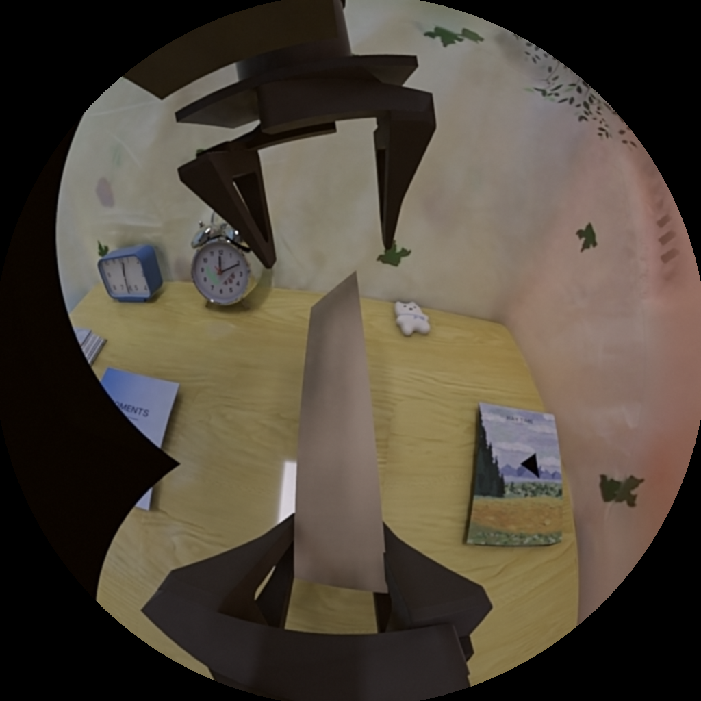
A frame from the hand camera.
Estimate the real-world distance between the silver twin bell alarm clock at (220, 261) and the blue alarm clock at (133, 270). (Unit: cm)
21 centimeters.
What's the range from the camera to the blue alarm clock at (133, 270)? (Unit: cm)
31 centimeters.
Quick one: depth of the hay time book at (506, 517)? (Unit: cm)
17 centimeters.
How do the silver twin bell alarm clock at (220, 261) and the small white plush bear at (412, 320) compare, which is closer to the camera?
The silver twin bell alarm clock.
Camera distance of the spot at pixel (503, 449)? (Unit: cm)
23 centimeters.
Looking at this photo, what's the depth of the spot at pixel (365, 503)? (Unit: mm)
73 millimeters.
